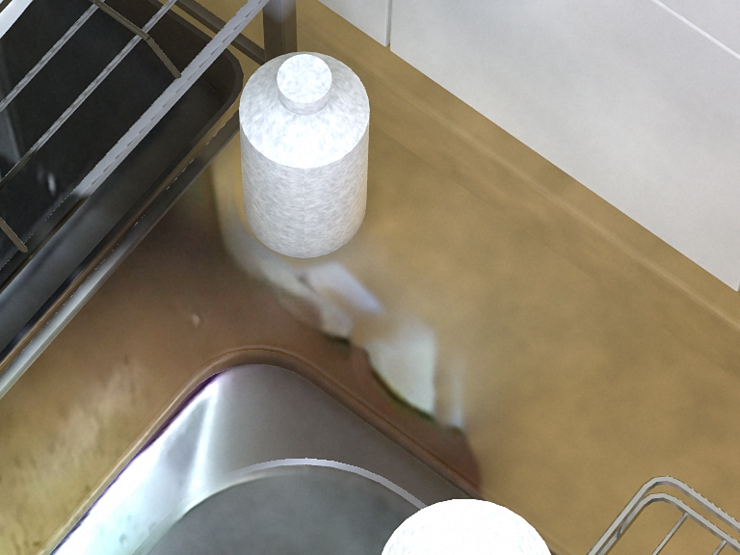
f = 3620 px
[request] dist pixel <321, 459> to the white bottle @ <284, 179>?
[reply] 0.14 m
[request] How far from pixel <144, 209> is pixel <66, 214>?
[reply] 0.13 m
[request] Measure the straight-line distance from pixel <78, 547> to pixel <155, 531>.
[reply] 0.04 m
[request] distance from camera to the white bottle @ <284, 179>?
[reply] 1.61 m
